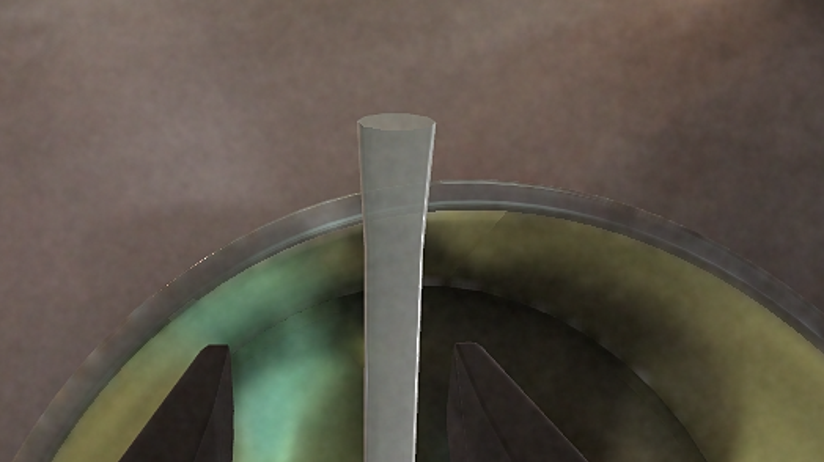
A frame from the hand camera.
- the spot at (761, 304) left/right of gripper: Right.
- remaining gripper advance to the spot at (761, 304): 0.007 m.
